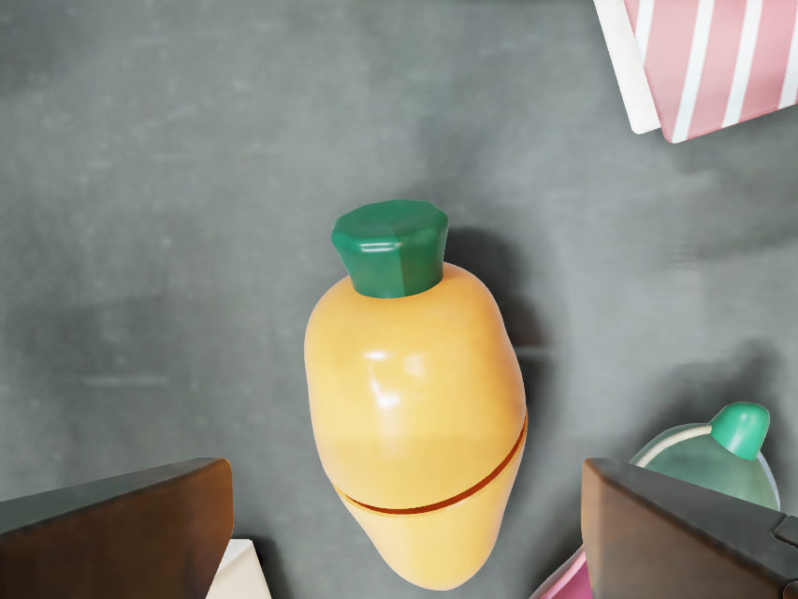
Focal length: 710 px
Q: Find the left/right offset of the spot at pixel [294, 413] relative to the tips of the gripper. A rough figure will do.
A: left: 0.04 metres
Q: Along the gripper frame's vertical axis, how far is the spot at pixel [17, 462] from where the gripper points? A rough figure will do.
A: down: 0.04 metres
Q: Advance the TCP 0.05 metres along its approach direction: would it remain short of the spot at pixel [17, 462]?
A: yes
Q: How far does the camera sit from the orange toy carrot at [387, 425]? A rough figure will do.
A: 0.11 metres
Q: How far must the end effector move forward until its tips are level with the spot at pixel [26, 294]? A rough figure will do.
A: 0.10 metres
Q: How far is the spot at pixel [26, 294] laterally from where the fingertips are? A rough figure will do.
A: left: 0.11 metres
